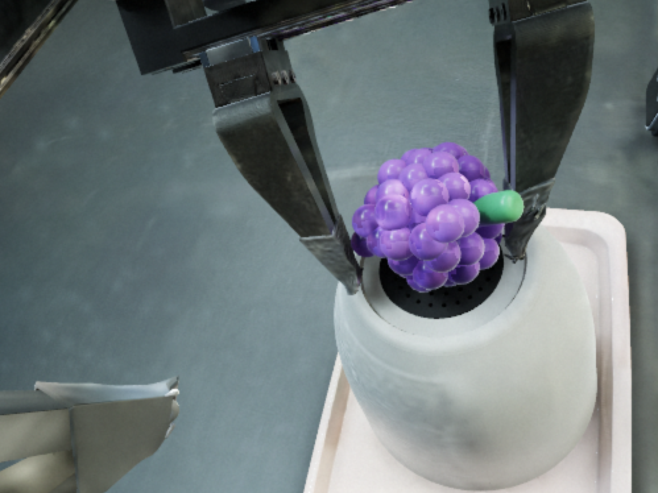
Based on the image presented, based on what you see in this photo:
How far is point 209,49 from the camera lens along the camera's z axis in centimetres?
16.5

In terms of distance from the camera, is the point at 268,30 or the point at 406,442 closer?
the point at 268,30

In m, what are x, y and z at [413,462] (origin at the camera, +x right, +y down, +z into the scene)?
(0.041, 0.103, 0.255)

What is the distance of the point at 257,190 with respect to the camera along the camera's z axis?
0.578 feet

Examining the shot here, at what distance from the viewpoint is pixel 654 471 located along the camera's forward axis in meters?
0.25

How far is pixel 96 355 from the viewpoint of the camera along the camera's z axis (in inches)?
15.49

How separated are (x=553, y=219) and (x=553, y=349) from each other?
0.15 m

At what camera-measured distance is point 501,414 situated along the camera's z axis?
0.660 ft

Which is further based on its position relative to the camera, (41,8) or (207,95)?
(41,8)

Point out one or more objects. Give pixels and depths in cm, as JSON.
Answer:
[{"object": "purple grapes", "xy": [427, 194], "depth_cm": 16.5}]

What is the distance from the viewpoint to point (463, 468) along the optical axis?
0.24 metres

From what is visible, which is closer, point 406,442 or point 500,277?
point 500,277

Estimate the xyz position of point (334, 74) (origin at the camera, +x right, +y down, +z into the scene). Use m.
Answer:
(0.005, -0.156, 0.498)

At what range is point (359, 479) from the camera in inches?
11.08

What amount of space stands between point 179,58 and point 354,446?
0.22 meters

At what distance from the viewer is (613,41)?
1.349 feet

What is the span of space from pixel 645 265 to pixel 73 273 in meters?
0.42

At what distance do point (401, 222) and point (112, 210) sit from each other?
15.18 inches
